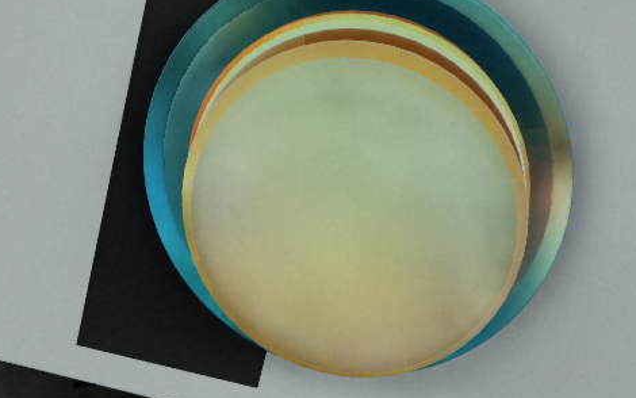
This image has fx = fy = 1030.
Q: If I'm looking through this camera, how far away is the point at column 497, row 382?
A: 257 mm
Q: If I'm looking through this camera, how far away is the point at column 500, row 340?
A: 255 mm
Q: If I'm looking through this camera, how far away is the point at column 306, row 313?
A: 185 mm
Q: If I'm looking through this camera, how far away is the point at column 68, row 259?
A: 257 mm
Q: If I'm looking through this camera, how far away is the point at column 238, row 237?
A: 183 mm
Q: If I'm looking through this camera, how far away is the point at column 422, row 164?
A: 178 mm
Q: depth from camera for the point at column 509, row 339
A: 255 mm
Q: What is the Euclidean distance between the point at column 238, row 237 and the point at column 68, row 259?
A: 88 mm
